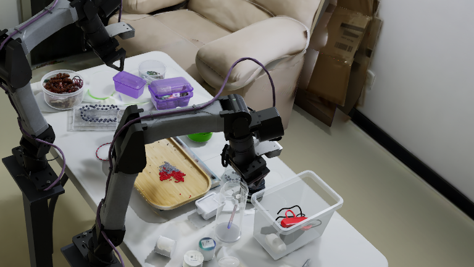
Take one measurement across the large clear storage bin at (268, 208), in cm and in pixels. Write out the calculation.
True size ≈ 25.7 cm
Opposite edges: (253, 233), (333, 190)
Apparent size = √((333 − 253)² + (233 − 190)²) = 91 px
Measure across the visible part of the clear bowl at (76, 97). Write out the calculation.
True size ≈ 13.2 cm
Opposite edges: (42, 89), (83, 89)
Apparent size = 83 − 42 = 41 px
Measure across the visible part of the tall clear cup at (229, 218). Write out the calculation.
True size ≈ 18.4 cm
Opposite edges: (225, 242), (236, 180)
Apparent size = √((236 − 225)² + (242 − 180)²) = 63 px
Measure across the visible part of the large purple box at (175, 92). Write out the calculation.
True size ≈ 14.3 cm
Opposite edges: (151, 96), (192, 90)
Apparent size = √((192 − 151)² + (96 − 90)²) = 41 px
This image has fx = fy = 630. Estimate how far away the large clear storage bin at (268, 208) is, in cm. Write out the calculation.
Distance from the camera = focal length × true size ÷ apparent size = 630 × 25.7 ÷ 91 = 177.9 cm
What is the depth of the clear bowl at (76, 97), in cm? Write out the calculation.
Distance from the camera = focal length × true size ÷ apparent size = 630 × 13.2 ÷ 41 = 202.8 cm
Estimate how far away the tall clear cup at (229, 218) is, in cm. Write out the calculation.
Distance from the camera = focal length × true size ÷ apparent size = 630 × 18.4 ÷ 63 = 184.0 cm
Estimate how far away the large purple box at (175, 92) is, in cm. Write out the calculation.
Distance from the camera = focal length × true size ÷ apparent size = 630 × 14.3 ÷ 41 = 219.7 cm
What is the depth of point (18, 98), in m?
1.64
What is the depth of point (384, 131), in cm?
342.5
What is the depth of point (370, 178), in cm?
321.5
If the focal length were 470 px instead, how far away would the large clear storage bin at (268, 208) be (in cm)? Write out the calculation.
Distance from the camera = focal length × true size ÷ apparent size = 470 × 25.7 ÷ 91 = 132.7 cm
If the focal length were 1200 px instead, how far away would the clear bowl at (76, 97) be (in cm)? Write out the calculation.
Distance from the camera = focal length × true size ÷ apparent size = 1200 × 13.2 ÷ 41 = 386.3 cm
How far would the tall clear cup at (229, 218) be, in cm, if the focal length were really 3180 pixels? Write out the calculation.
Distance from the camera = focal length × true size ÷ apparent size = 3180 × 18.4 ÷ 63 = 928.8 cm
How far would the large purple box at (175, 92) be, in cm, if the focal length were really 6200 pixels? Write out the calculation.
Distance from the camera = focal length × true size ÷ apparent size = 6200 × 14.3 ÷ 41 = 2162.4 cm
